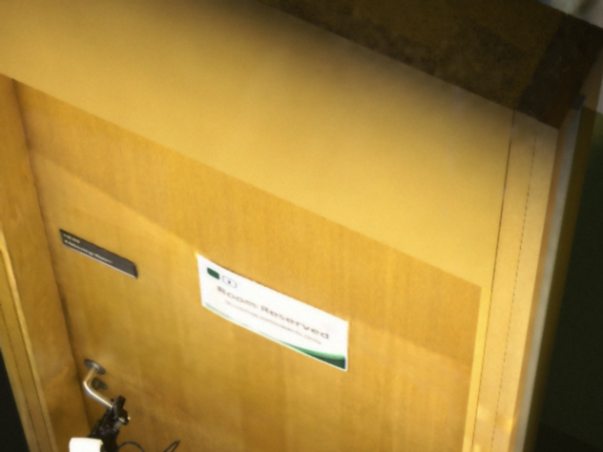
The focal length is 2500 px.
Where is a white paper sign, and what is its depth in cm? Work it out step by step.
Position in the image: (280, 309)
Edges: (199, 281), (347, 348)
Size in pixels = √((347 - 199)² + (348 - 281)²) = 162 px
Real size ≈ 29.6 cm
Depth = focal length · real size / size in pixels = 2500 · 29.6 / 162 = 456.8 cm
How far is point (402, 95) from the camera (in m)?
3.342
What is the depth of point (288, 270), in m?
4.282
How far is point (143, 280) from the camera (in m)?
4.623
